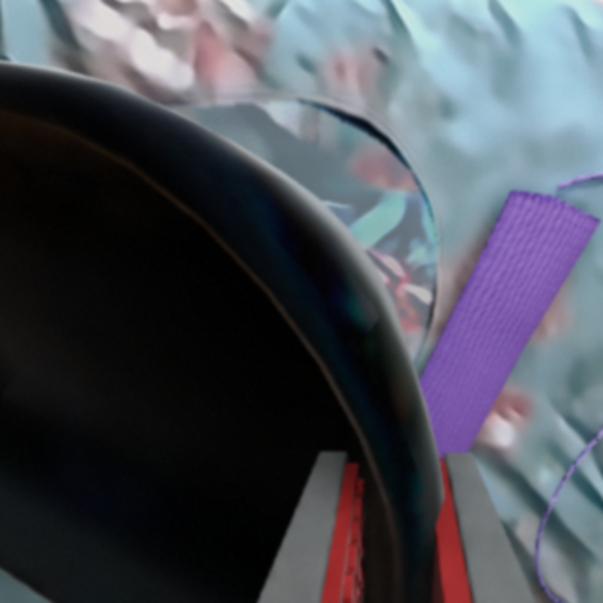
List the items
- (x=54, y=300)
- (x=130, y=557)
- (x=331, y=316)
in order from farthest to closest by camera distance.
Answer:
(x=130, y=557), (x=54, y=300), (x=331, y=316)

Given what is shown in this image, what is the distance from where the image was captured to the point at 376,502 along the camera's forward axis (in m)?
0.103

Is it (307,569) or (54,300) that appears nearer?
(307,569)

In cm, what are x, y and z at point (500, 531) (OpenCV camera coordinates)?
(2.7, 2.8, 5.3)

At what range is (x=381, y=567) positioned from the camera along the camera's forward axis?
0.323ft

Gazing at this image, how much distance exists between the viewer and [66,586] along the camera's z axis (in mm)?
191

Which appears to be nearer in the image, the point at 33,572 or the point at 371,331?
the point at 371,331

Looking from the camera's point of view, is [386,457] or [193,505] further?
[193,505]

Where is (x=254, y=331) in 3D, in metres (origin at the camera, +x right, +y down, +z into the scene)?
(-0.010, 0.005, 0.117)

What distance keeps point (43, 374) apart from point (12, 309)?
0.101 feet

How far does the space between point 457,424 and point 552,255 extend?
0.432ft

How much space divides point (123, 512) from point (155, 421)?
0.147 feet

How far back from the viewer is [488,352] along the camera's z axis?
0.227 meters

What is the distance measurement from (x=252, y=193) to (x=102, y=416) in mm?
168

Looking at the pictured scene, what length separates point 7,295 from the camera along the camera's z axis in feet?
0.602

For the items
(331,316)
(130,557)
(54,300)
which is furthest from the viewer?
(130,557)

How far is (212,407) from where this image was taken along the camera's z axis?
0.148 m

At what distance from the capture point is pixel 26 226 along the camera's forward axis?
0.492 feet

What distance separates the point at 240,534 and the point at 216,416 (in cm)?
5.0

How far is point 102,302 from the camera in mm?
150

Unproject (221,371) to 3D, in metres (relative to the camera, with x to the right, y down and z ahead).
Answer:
(-0.020, 0.017, 0.135)

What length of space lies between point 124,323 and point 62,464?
0.095 meters

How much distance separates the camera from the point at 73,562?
195mm
